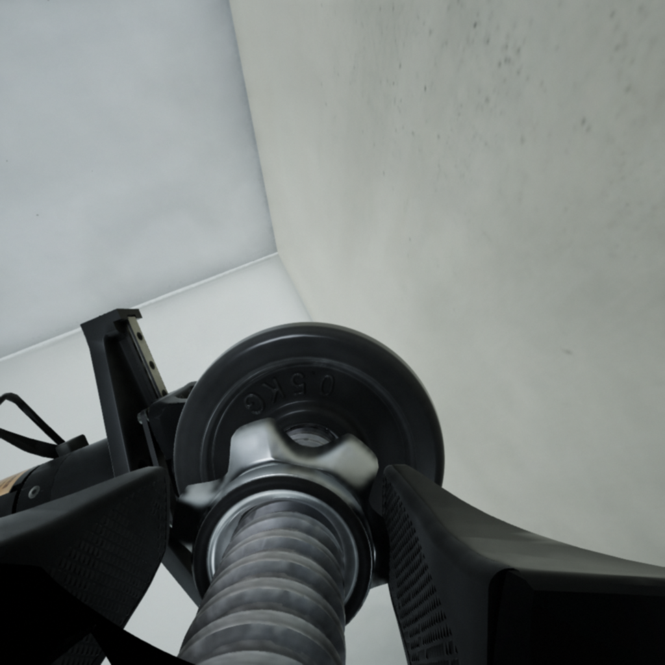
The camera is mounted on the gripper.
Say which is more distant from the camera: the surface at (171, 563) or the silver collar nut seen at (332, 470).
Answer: The surface at (171, 563)
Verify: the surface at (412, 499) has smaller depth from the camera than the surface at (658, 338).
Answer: Yes
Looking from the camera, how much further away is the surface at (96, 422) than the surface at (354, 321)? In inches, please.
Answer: 7.6 inches
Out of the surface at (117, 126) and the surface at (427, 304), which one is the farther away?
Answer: The surface at (117, 126)
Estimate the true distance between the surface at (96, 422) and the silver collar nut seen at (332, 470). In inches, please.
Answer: 30.2 inches
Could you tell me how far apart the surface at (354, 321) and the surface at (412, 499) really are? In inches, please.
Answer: 17.7 inches
